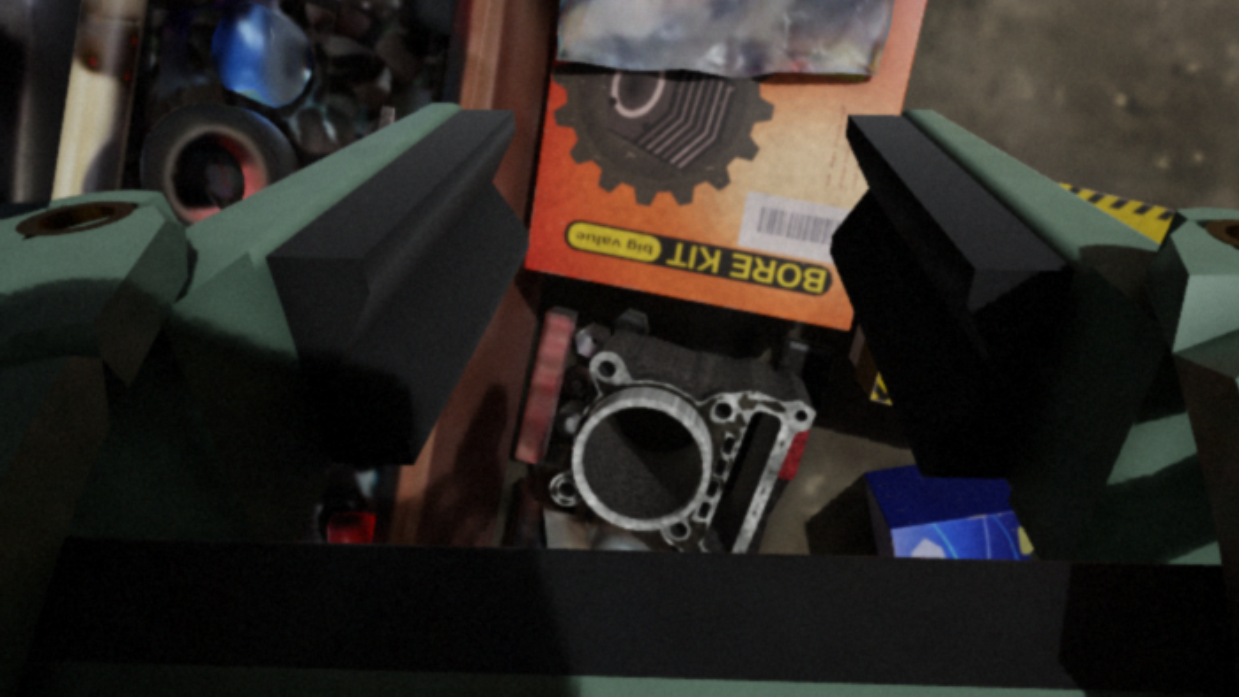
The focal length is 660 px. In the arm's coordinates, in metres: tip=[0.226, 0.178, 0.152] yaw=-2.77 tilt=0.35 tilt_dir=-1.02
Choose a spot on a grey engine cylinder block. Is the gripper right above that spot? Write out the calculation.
Grey engine cylinder block: pixel (664, 490)
Where the gripper would land: (717, 191)
Gap right in the picture ≈ -0.025 m
Gap up in the picture ≈ -0.166 m
Picture right, in the arm's axes = (cos(yaw), sin(yaw)) = (cos(-2.77), sin(-2.77)) = (-0.932, -0.363)
Picture up, in the arm's axes = (-sin(yaw), cos(yaw)) = (0.363, -0.932)
Move = gap right * picture right + gap up * picture up = -0.025 * (-0.932, -0.363) + (-0.166) * (0.363, -0.932) = (-0.037, 0.164) m
Target = tip + move = (0.226, 0.178) + (-0.037, 0.164) = (0.189, 0.342) m
Distance to move = sqrt((-0.037)^2 + 0.164^2) = 0.168 m
Lined up (within 0.02 m)? 0.168 >= 0.02, so no
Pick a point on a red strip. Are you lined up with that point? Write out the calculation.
Red strip: pixel (546, 405)
Where the gripper would land: (717, 191)
Gap right in the picture ≈ -0.104 m
Gap up in the picture ≈ -0.133 m
Picture right, in the arm's axes = (cos(yaw), sin(yaw)) = (cos(-2.77), sin(-2.77)) = (-0.932, -0.363)
Picture up, in the arm's axes = (-sin(yaw), cos(yaw)) = (0.363, -0.932)
Move = gap right * picture right + gap up * picture up = -0.104 * (-0.932, -0.363) + (-0.133) * (0.363, -0.932) = (0.049, 0.162) m
Target = tip + move = (0.226, 0.178) + (0.049, 0.162) = (0.275, 0.340) m
Distance to move = sqrt(0.049^2 + 0.162^2) = 0.169 m
Lined up (within 0.02 m)? 0.169 >= 0.02, so no
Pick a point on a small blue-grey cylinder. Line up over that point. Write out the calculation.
Small blue-grey cylinder: pixel (264, 62)
Where the gripper would land: (717, 191)
Gap right in the picture ≈ -0.192 m
Gap up in the picture ≈ 0.049 m
Picture right, in the arm's axes = (cos(yaw), sin(yaw)) = (cos(-2.77), sin(-2.77)) = (-0.932, -0.363)
Picture up, in the arm's axes = (-sin(yaw), cos(yaw)) = (0.363, -0.932)
Move = gap right * picture right + gap up * picture up = -0.192 * (-0.932, -0.363) + 0.049 * (0.363, -0.932) = (0.197, 0.024) m
Target = tip + move = (0.226, 0.178) + (0.197, 0.024) = (0.423, 0.202) m
Distance to move = sqrt(0.197^2 + 0.024^2) = 0.198 m
Lined up before moving (within 0.02 m)? 0.198 >= 0.02, so no
